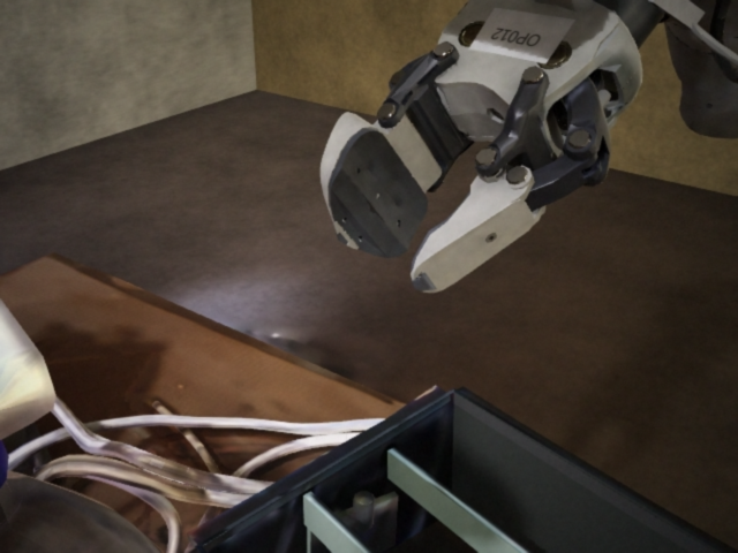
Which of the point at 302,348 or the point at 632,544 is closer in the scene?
the point at 632,544

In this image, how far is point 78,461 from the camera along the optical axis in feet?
1.108

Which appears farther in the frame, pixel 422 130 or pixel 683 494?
pixel 683 494

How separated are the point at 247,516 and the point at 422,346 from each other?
63.62 inches

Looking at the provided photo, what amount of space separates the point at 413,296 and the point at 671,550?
5.997ft

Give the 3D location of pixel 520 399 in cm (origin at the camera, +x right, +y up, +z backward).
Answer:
(33.2, -26.9, -175.4)

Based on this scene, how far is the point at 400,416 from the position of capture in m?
0.384

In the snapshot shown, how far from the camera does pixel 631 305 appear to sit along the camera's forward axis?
210.6cm

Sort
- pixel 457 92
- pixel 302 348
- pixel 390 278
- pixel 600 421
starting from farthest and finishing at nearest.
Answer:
pixel 390 278
pixel 302 348
pixel 600 421
pixel 457 92

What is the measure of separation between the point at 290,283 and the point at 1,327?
7.010 feet

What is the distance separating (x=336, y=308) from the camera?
209.0 cm

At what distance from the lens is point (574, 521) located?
357 millimetres

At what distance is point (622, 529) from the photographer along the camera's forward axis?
0.335 metres

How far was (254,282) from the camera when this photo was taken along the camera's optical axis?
2206 millimetres

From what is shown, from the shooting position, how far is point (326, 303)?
211.0 centimetres

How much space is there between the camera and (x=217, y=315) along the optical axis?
80.93 inches

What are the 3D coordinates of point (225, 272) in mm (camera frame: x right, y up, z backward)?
(-404, 11, -2256)

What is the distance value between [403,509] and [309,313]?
1670 millimetres

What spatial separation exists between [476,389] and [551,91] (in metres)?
1.546

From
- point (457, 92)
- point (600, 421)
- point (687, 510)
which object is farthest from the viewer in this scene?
point (600, 421)

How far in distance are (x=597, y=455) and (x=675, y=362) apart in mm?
418

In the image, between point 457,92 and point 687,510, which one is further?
point 687,510

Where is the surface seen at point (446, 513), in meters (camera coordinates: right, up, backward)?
(0.034, -0.105, -0.354)
